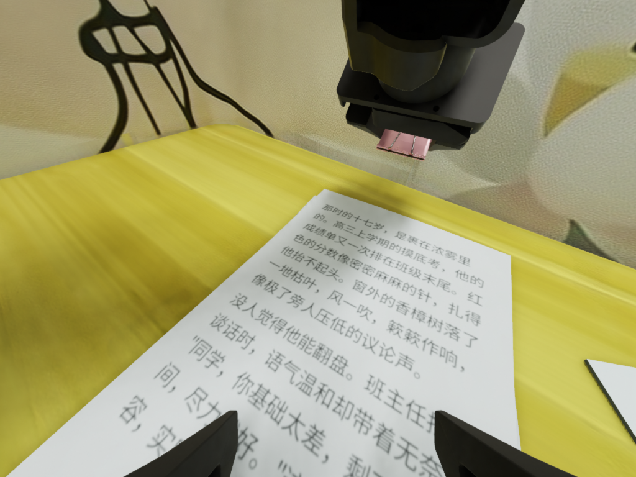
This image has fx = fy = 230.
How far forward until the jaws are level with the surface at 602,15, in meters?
0.089 meters from the fingertips.

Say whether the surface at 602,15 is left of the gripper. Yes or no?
No

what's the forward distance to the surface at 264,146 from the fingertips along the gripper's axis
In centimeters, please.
Estimated 31.5 centimeters.

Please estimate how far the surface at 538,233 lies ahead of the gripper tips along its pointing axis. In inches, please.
7.2 inches more.

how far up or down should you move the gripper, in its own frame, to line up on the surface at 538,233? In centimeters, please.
You'd move 7.3 centimeters up.

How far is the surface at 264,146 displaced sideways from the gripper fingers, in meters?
Roughly 0.099 meters to the left.

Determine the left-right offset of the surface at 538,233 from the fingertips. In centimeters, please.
24.9 centimeters to the right, roughly.

